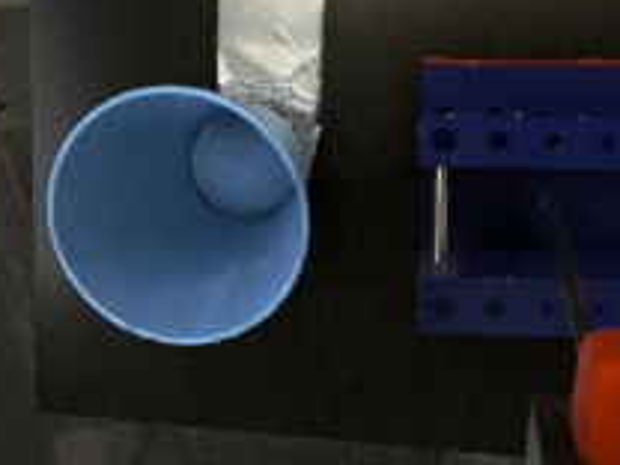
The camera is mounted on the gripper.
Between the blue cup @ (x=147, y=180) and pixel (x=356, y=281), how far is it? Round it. ~11 centimeters
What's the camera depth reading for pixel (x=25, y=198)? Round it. ~152 centimeters
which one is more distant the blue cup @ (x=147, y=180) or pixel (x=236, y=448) pixel (x=236, y=448)
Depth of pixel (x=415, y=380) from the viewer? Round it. ~49 centimeters
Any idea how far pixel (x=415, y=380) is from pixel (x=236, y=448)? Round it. ~112 centimeters
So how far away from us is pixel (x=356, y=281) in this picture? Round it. ~48 centimeters
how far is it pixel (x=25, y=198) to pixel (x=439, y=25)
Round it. ~117 centimeters
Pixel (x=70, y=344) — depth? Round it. ~51 centimeters
